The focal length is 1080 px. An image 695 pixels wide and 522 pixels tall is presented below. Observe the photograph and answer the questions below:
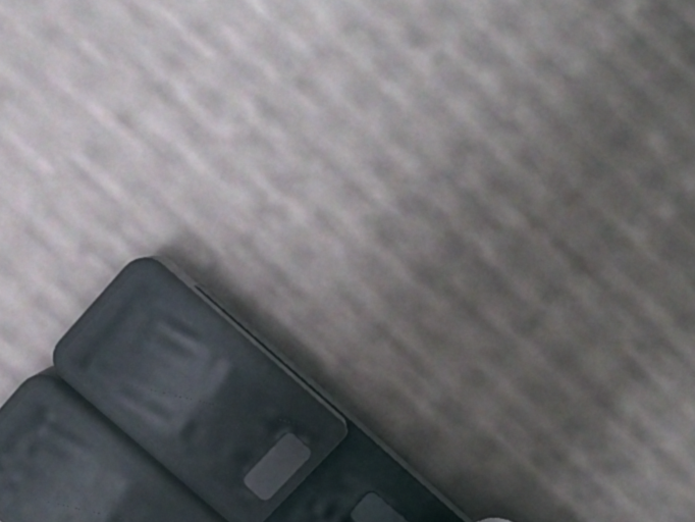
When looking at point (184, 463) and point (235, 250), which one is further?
point (235, 250)

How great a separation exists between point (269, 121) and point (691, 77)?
88 mm

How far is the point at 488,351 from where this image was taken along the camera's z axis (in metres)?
0.228

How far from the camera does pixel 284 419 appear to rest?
0.662 ft

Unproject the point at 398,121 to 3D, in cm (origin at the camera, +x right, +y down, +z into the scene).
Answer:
(1.1, -2.9, 22.6)

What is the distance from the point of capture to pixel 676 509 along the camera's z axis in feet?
0.758

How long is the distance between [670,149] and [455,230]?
4.7cm

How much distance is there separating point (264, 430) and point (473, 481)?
52 millimetres

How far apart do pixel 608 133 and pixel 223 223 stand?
8.2 centimetres

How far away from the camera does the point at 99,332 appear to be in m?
0.200

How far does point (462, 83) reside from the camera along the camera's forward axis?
227mm

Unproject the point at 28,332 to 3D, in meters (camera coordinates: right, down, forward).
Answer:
(-0.067, 0.015, 0.224)

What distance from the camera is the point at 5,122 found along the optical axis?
8.77 inches

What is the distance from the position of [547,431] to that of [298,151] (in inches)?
3.10

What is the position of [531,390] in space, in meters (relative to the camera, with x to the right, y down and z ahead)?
(0.039, 0.027, 0.229)

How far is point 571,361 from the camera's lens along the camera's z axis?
229mm

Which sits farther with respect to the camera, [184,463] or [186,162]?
[186,162]

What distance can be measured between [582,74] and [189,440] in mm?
109

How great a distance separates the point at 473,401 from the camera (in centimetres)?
22.9

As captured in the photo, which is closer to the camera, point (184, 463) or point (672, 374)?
point (184, 463)

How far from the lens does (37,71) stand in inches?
8.77
